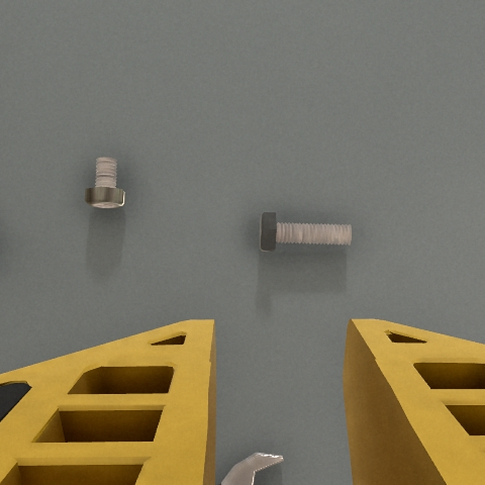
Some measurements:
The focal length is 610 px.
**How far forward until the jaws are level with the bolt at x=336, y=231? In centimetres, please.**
6.9 centimetres.

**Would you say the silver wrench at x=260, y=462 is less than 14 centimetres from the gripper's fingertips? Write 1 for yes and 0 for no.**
1

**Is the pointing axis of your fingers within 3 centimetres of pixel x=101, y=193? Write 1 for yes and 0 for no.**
0

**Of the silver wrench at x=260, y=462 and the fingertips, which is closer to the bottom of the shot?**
The silver wrench at x=260, y=462.

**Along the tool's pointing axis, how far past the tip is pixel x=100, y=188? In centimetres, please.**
7.4 centimetres.

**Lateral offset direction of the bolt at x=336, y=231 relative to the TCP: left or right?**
Right.

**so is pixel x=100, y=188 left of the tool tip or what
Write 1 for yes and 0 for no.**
1

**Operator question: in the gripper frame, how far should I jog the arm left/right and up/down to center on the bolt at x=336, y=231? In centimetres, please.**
2.0 centimetres to the right, 1.9 centimetres down.

